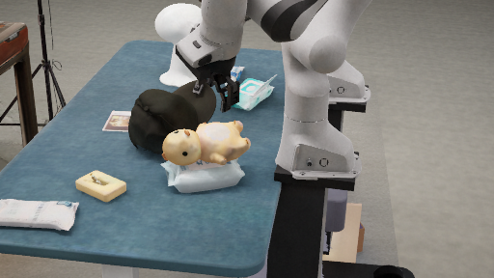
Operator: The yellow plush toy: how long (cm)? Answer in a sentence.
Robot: Judging from the image, the yellow plush toy is about 21cm long.
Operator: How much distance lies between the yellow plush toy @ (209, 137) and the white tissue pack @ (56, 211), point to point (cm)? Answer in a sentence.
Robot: The 3D distance between the yellow plush toy @ (209, 137) and the white tissue pack @ (56, 211) comes to 40cm.
